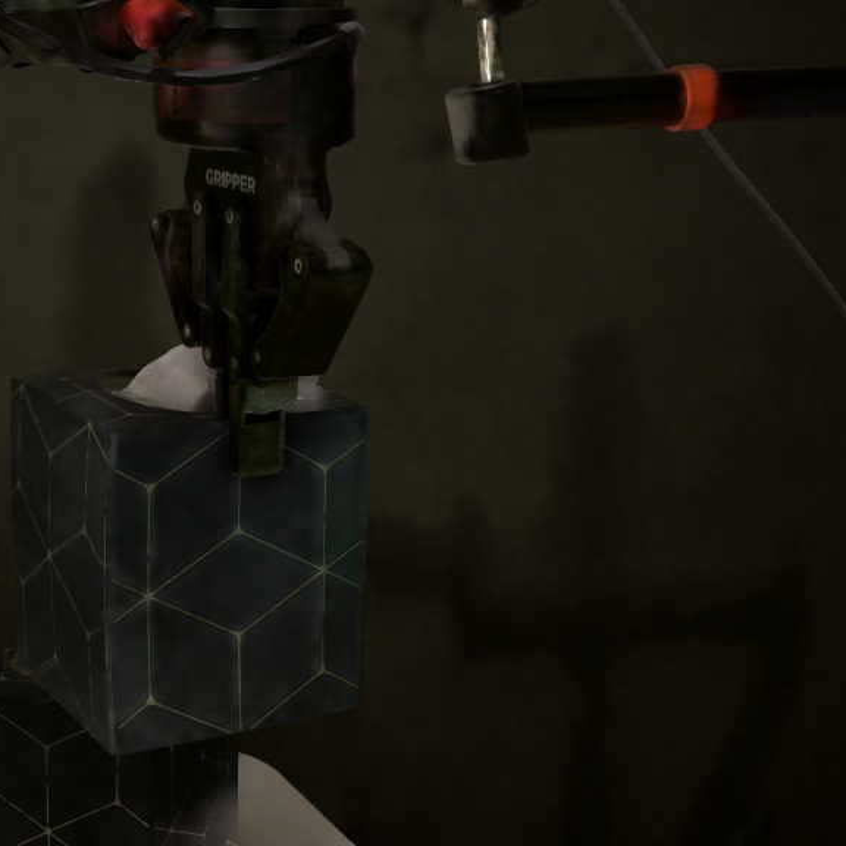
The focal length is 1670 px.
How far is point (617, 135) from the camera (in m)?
1.162
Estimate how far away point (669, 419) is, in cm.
122.9
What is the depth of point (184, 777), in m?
0.808
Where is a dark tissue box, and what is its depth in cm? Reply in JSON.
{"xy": [222, 564], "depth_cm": 65.4}
